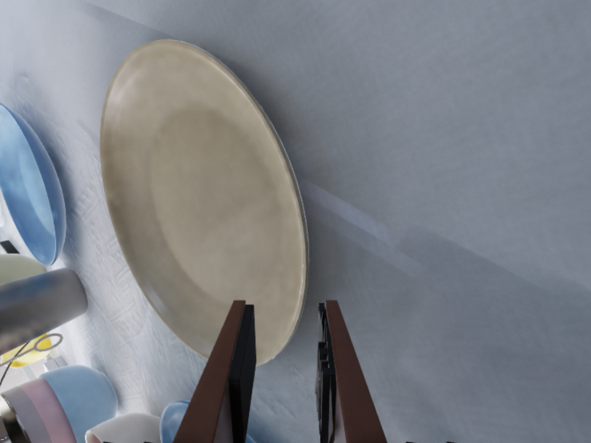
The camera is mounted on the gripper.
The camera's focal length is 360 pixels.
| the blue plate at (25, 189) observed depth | 489 millimeters |
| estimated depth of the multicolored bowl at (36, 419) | 409 millimeters |
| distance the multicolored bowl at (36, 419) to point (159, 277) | 290 millimeters |
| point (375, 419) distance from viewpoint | 82 millimeters |
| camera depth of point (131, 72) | 216 millimeters |
